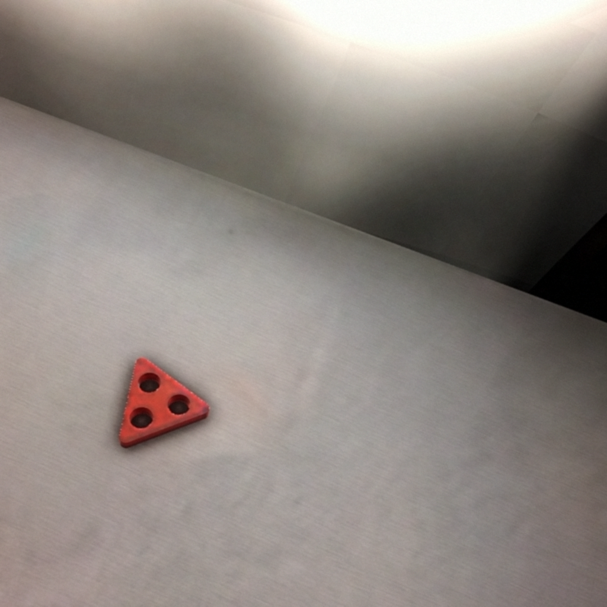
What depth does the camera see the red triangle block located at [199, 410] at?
The camera is 349 millimetres from the red triangle block located at [199, 410].

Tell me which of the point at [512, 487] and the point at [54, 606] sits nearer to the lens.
It looks like the point at [54, 606] is nearer.

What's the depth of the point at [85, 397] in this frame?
348 millimetres from the camera.

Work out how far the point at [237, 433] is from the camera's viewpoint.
It's roughly 355 millimetres from the lens.

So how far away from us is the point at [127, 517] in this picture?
The depth is 318 millimetres.

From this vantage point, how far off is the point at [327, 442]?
The point at [327, 442] sits about 364 millimetres away.

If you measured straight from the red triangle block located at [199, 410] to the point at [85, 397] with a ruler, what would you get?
Around 67 millimetres.

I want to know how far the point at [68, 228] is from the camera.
Somewhere near 410 millimetres.

